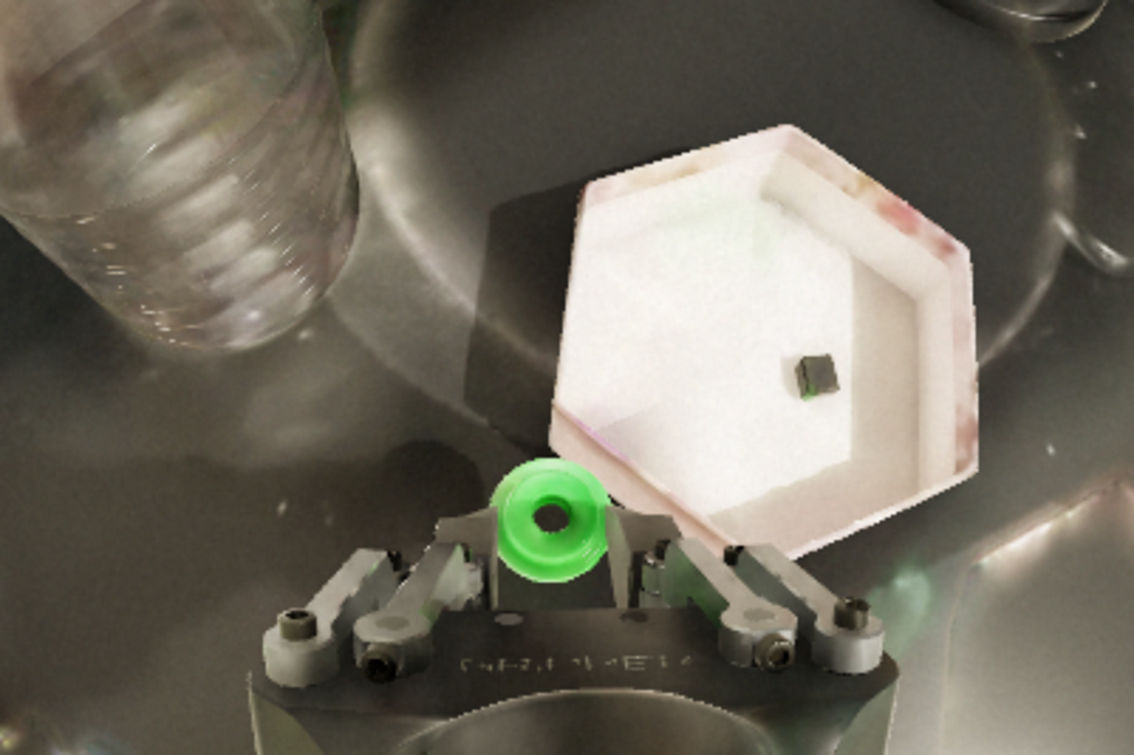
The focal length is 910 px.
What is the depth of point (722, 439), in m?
0.301
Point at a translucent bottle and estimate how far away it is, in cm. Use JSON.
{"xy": [182, 12], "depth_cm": 18.3}
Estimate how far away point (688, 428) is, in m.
0.302
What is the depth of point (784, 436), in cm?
30.1
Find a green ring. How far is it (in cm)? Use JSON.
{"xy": [569, 547], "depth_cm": 22.5}
